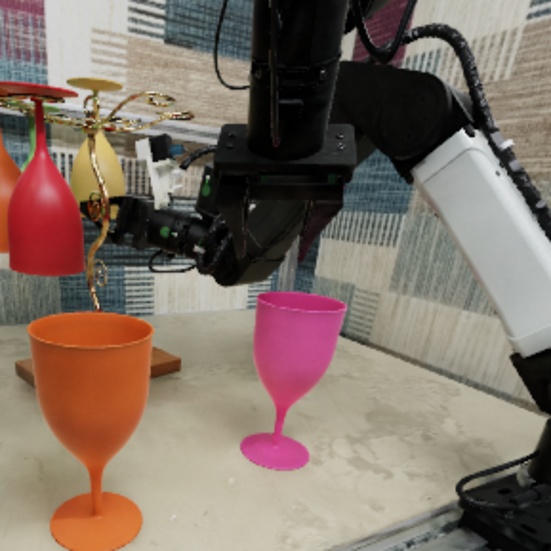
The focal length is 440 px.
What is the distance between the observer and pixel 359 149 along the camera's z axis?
536mm

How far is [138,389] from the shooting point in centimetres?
27.0

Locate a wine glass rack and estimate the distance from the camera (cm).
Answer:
(96, 244), 57.5 cm

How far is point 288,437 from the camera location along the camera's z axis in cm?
49.2

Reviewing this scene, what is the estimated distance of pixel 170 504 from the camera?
13.33 inches

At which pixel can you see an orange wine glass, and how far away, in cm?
[79, 368], 24.1 cm

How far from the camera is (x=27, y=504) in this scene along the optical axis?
301mm

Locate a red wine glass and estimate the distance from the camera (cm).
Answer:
(37, 199), 43.4 cm

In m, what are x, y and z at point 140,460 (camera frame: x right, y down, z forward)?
(-0.138, 0.190, 0.396)

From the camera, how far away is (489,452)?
54.1cm

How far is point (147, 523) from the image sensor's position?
309mm

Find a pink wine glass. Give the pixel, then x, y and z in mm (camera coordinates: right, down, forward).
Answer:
[306,349], at (21, 76, 406)

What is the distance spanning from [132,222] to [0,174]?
0.586 ft

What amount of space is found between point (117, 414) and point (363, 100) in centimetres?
36.9

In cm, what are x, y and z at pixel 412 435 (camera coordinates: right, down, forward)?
(16.0, 20.9, 55.3)

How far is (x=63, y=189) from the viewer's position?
1.494 feet
